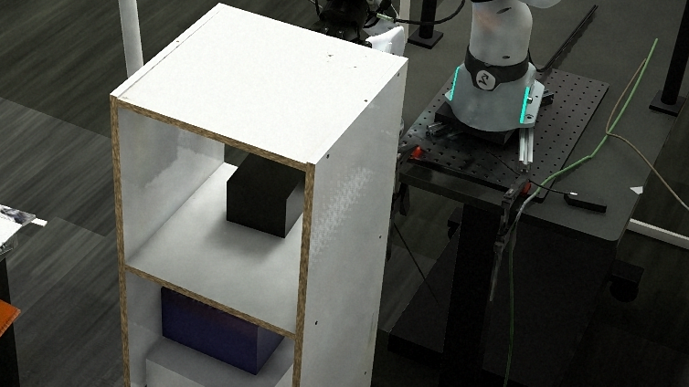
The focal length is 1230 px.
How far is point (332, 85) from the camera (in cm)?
169.3
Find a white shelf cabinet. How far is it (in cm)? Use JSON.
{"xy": [262, 279], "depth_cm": 180.6}
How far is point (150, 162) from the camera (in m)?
1.803
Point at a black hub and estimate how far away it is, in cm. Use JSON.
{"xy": [577, 203], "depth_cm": 227.7}
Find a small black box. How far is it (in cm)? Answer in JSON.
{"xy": [257, 212], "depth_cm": 187.8}
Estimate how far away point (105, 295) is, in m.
3.382
